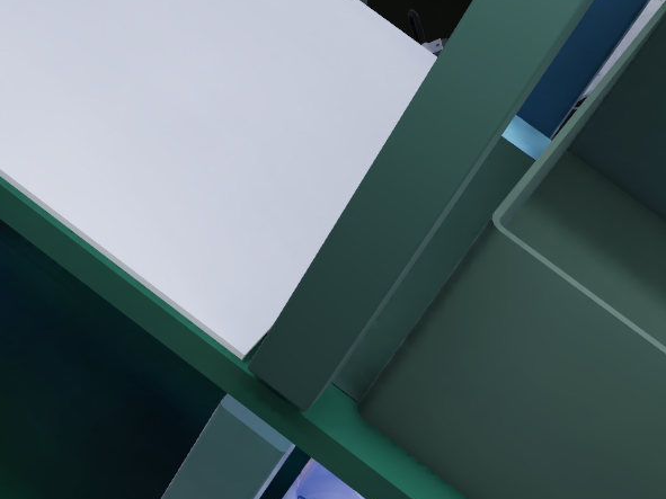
| range to the spot at pixel x=436, y=207 | 0.9 m |
| depth offset the spot at pixel x=602, y=241 relative to the spot at pixel x=565, y=20 | 0.5 m |
| estimated depth of the spot at pixel x=162, y=472 | 1.5 m |
